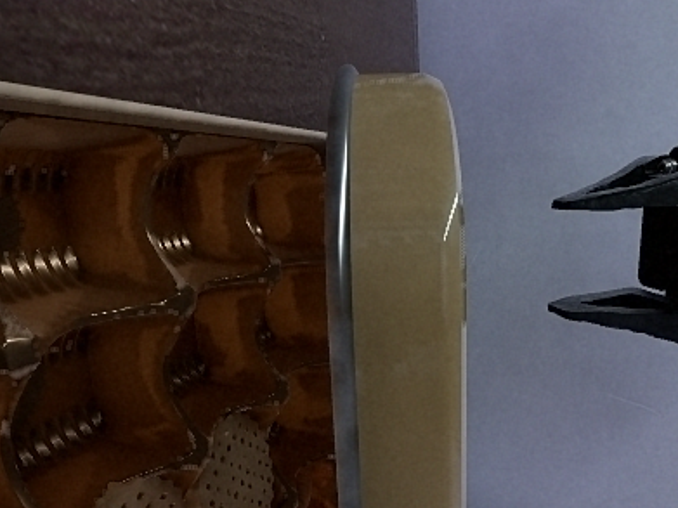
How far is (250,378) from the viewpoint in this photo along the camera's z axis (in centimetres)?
19.5

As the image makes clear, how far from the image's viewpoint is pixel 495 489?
0.600 metres

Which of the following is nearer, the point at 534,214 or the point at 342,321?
the point at 342,321

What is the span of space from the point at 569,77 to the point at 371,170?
50.4 cm

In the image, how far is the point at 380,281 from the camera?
0.145 ft

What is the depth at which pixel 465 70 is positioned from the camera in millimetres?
515

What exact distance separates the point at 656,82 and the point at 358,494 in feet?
1.703

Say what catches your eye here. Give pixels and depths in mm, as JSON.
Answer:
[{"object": "pricked cracker", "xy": [243, 474], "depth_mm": 179}, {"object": "beige cookie box", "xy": [47, 99], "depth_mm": 95}, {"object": "rectangular box lid", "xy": [394, 278], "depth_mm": 44}]

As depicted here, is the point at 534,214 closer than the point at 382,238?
No

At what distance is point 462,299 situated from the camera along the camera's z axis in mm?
44

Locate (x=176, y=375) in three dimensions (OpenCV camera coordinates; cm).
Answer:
(-5.4, 4.3, 18.9)

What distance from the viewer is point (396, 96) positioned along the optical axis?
52 millimetres

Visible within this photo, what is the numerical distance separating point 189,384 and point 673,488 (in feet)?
1.837

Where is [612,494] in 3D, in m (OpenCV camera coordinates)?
(0.310, 0.271, 0.539)

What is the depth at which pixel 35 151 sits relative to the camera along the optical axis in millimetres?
141

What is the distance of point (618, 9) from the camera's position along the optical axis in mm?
449

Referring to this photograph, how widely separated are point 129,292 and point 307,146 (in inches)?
3.49
